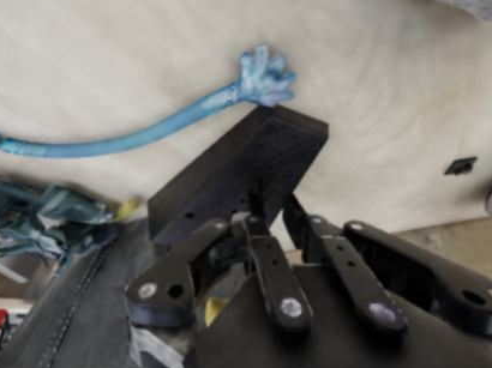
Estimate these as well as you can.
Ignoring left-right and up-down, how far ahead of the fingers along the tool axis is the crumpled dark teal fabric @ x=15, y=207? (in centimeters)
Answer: about 3.6 centimeters
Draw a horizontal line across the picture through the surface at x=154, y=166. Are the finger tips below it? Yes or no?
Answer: yes
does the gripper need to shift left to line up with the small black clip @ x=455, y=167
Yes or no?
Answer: no
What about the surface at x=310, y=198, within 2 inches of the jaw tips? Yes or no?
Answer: no
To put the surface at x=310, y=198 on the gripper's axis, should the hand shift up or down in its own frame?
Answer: down
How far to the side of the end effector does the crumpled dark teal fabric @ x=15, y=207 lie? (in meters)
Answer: left: 0.231 meters
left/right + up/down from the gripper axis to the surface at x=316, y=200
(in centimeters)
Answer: right: 7.7 centimeters / down: 4.3 centimeters
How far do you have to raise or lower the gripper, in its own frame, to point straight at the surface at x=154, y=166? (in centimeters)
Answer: up: 1.4 centimeters
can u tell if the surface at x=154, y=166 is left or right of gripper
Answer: left
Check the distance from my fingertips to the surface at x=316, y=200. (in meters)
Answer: about 0.133 meters
